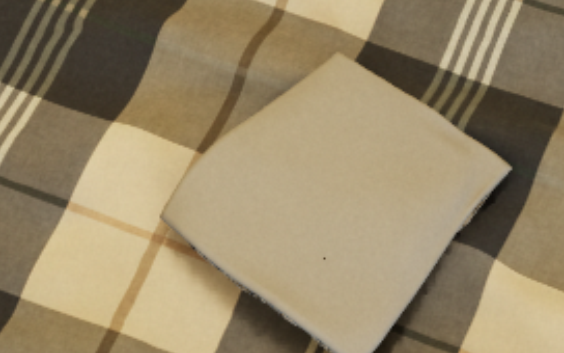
| the folded cloth square @ (x=314, y=235) camera depth (centimeters) | 117.8 |
| Euclidean the folded cloth square @ (x=314, y=235)–pixel (x=498, y=302) (centimeters) | 14.0 |
| pixel (x=509, y=231) to pixel (x=144, y=331) straight line (centimeters) | 27.2 |
| pixel (x=498, y=302) distance to camera (centimeters) | 118.4 |
| direct distance pixel (x=359, y=19)–pixel (x=303, y=216) (centimeters) | 19.9 |
| pixel (x=276, y=289) to pixel (x=19, y=158) dist (centimeters) | 22.7 |
| pixel (x=19, y=158) z-depth (centimeters) | 123.9 |
| pixel (x=303, y=216) camera distance (centimeters) | 118.4 |
